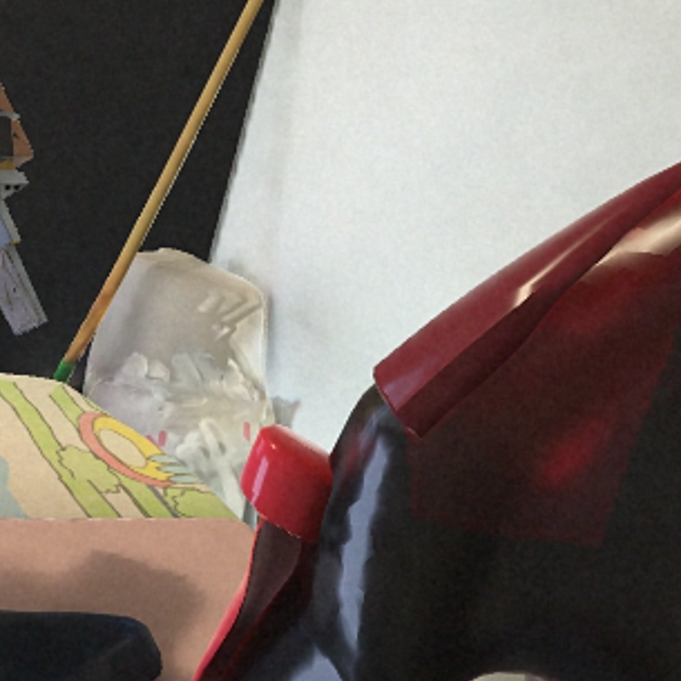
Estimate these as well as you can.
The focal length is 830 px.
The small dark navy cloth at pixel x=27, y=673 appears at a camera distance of 34.5 cm.
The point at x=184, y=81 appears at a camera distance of 163.7 cm.
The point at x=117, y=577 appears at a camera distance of 48.8 cm.
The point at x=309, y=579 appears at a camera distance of 11.6 cm.
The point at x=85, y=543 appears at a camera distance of 51.2 cm.
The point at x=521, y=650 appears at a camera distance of 10.8 cm.
